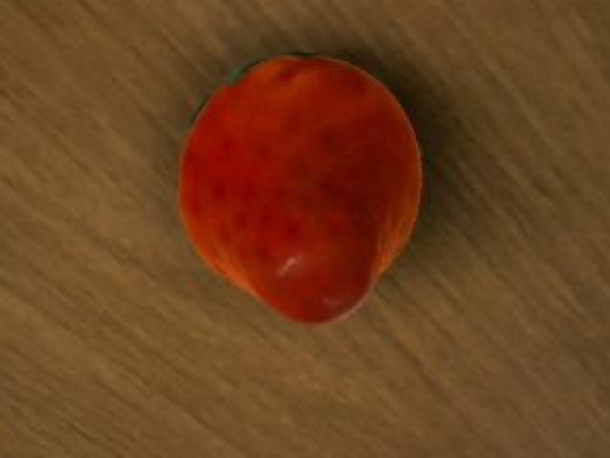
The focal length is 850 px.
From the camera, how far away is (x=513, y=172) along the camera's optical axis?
17.1 cm

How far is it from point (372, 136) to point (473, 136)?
0.122 ft

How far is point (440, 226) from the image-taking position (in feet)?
0.580

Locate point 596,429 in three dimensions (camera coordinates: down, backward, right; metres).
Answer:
(0.049, -0.208, 0.070)

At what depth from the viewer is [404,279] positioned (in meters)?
0.184

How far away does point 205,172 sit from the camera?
138 millimetres

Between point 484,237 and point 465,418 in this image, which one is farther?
point 465,418

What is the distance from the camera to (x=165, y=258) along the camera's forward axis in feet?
0.588

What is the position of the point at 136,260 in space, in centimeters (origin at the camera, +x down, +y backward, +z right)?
(0.7, -17.9, -3.6)

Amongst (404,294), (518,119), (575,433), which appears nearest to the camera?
(518,119)

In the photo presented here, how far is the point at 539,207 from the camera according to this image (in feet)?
0.574

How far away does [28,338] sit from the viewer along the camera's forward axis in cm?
19.0

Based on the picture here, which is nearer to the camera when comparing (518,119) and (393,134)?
(393,134)

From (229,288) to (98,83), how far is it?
5.3cm

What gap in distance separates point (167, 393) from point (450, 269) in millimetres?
72

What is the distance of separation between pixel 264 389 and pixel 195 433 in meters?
0.022

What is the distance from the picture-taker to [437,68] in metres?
0.159

